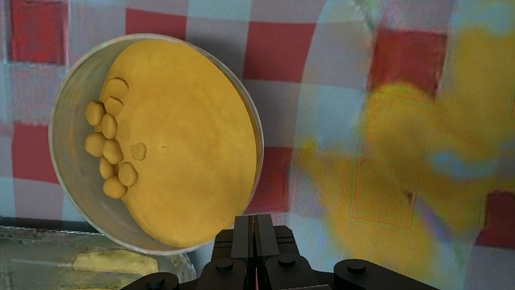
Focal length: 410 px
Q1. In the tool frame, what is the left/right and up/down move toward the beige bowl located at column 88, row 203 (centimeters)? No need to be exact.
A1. 9 to the left / 1 down

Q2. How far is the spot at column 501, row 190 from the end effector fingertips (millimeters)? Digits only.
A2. 173

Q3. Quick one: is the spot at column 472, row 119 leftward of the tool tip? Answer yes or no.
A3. No

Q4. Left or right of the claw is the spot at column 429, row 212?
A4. right

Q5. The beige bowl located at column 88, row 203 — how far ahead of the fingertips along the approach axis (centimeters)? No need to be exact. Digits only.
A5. 8

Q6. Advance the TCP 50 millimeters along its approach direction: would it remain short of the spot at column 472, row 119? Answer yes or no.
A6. Yes

